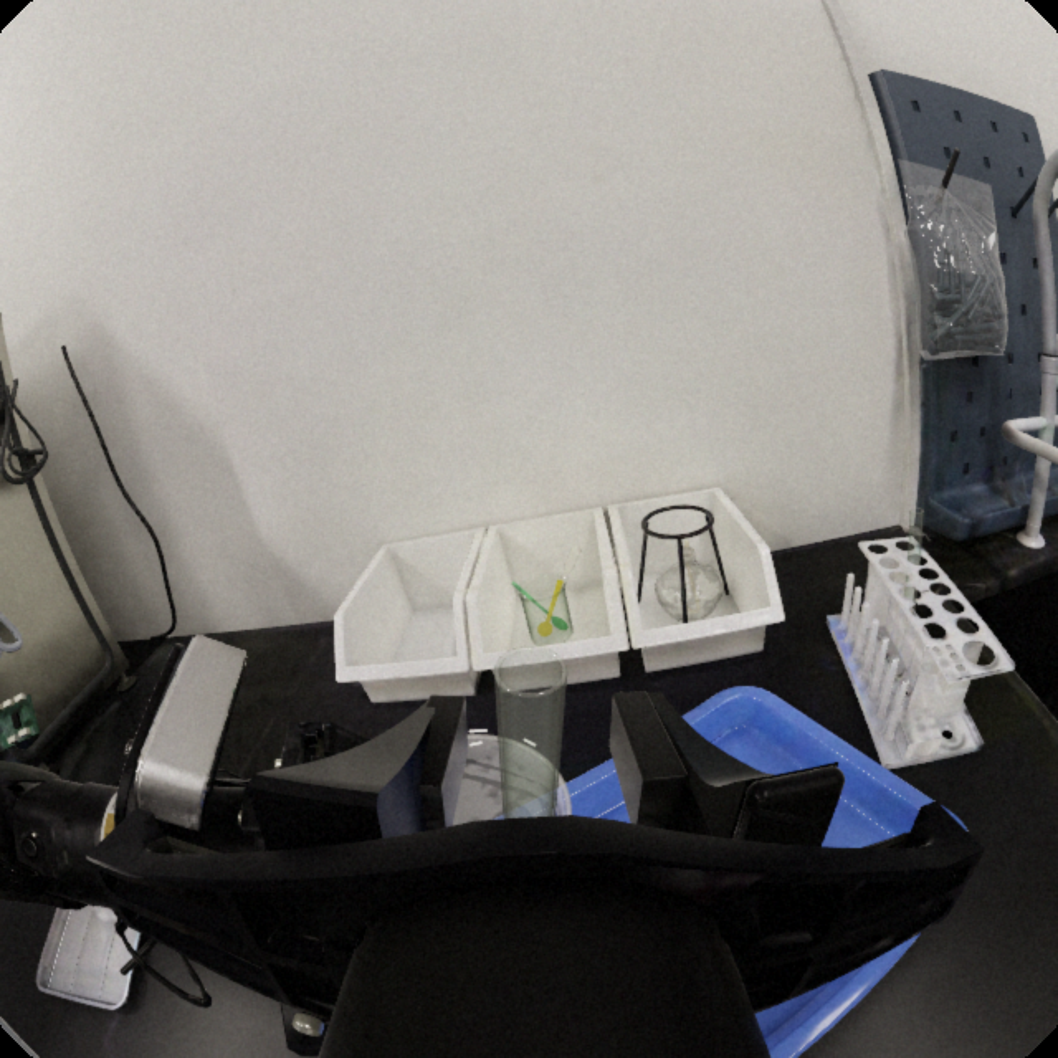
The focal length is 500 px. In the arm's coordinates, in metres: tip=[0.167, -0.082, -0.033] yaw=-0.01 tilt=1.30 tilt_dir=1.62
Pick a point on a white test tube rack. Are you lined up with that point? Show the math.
White test tube rack: pixel (928, 711)
Where the gripper would land, going straight down: (554, 777)
Offset right in the picture ≈ 0.304 m
Offset up in the picture ≈ 0.125 m
Picture right, in the arm's axes = (cos(yaw), sin(yaw)) = (cos(-0.01), sin(-0.01)) = (1.000, -0.010)
Picture up, in the arm's axes = (-sin(yaw), cos(yaw)) = (0.010, 1.000)
Move = offset right * picture right + offset up * picture up = 0.304 * (1.000, -0.010) + 0.125 * (0.010, 1.000) = (0.305, 0.122) m
Target = tip + move = (0.167, -0.082) + (0.305, 0.122) = (0.472, 0.040) m
Length of the move = sqrt(0.305^2 + 0.122^2) = 0.328 m
Lined up (within 0.02 m)? 0.328 >= 0.02, so no
